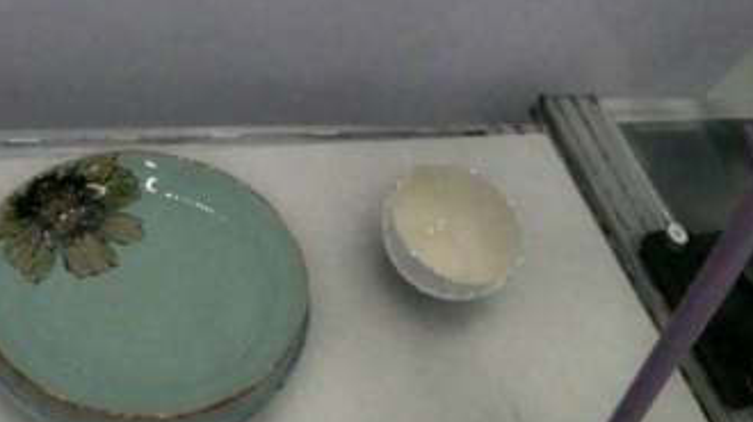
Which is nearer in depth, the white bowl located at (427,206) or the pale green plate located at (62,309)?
the pale green plate
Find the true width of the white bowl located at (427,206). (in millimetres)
about 121 mm
